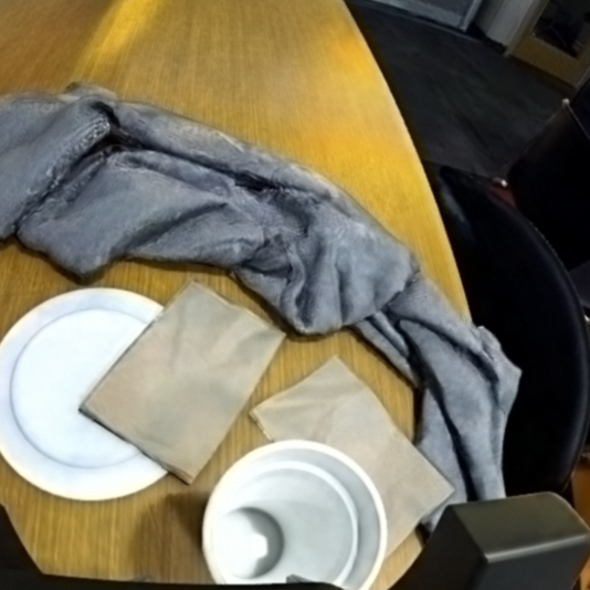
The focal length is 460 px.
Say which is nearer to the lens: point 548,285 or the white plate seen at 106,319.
The white plate seen at 106,319.
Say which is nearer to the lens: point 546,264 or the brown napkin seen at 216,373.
The brown napkin seen at 216,373.
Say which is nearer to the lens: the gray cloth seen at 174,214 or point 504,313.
The gray cloth seen at 174,214.
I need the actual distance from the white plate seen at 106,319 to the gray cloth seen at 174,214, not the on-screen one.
11.0 centimetres.
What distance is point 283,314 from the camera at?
40.9 centimetres.
